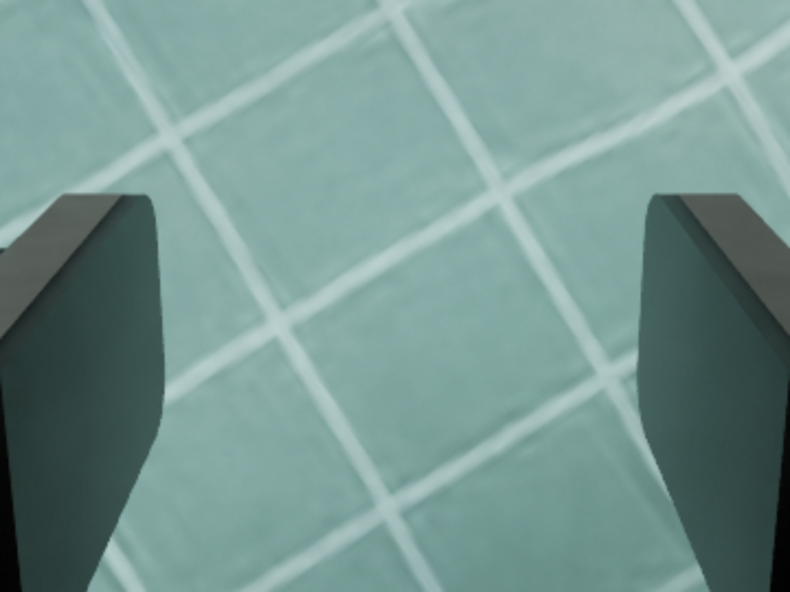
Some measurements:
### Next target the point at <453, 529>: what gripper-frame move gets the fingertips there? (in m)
right 0.009, down 0.086 and forward 0.102

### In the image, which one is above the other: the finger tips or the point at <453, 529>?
the finger tips

